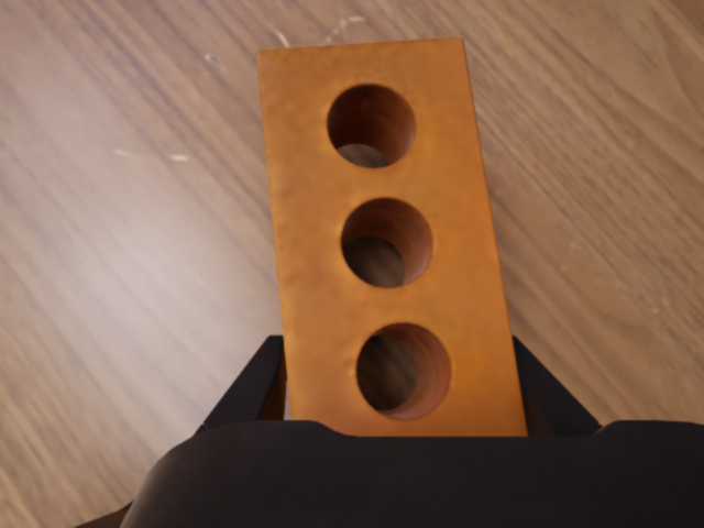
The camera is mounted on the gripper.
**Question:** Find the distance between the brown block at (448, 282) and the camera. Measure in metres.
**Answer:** 0.134 metres

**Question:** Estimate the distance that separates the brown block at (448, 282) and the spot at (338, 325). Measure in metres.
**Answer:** 0.026 metres

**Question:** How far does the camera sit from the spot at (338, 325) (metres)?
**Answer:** 0.130 metres

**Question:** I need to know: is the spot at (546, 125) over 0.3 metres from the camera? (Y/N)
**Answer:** N

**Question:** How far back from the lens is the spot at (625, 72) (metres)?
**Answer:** 0.211 metres

